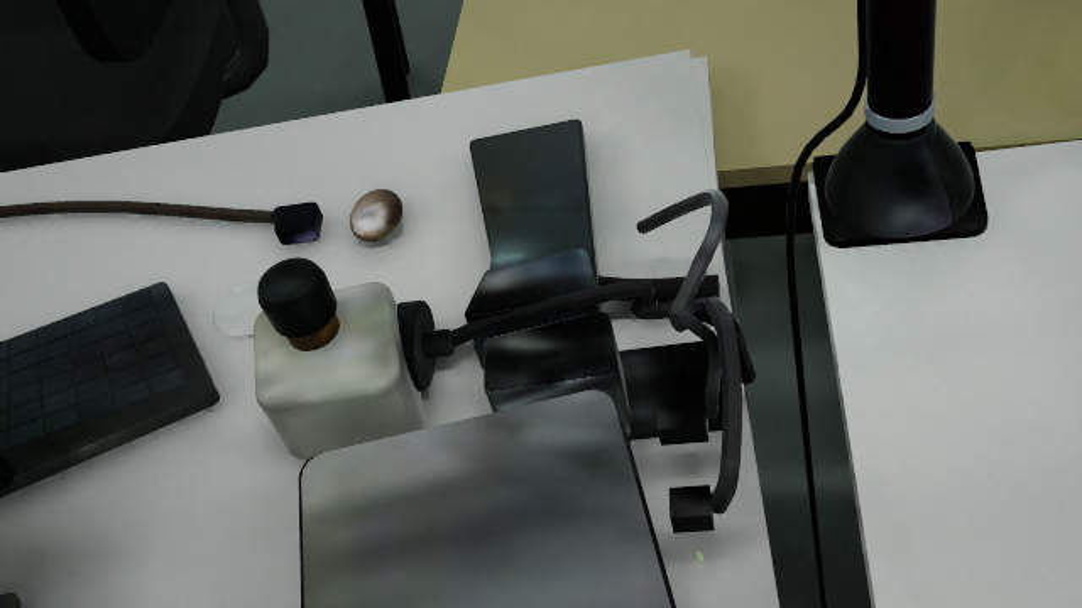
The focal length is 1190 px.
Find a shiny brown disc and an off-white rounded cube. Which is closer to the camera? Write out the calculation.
Shiny brown disc: at (387, 206), depth ≈ 69.0 cm
Off-white rounded cube: at (310, 365), depth ≈ 56.9 cm
Comparison: 56.9 < 69.0
Closer to the camera: off-white rounded cube
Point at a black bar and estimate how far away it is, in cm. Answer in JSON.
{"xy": [382, 16], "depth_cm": 154.7}
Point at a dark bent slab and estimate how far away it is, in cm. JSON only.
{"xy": [526, 186], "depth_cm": 67.0}
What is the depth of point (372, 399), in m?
0.556
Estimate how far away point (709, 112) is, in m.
0.716
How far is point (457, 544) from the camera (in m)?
0.476
